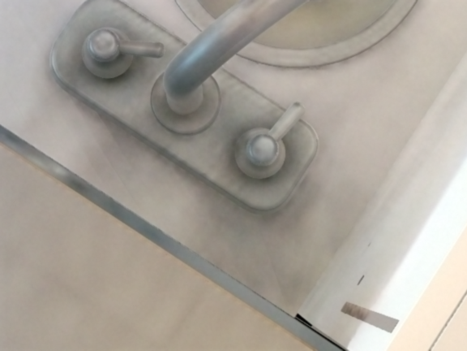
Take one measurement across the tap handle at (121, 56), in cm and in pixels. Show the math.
Physical size ≈ 2.3 cm
Edges: (115, 77), (127, 37)
Size in pixels = √((127 − 115)² + (77 − 37)²) = 42 px
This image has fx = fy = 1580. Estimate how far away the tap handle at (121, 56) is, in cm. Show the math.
Depth = focal length × physical size / size in pixels = 1580 × 2.3 / 42 = 86.5 cm
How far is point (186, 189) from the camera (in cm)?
89.2
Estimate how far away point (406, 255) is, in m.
0.595
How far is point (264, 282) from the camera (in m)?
0.893
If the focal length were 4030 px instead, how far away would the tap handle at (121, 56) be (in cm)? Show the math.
Depth = focal length × physical size / size in pixels = 4030 × 2.3 / 42 = 220.7 cm
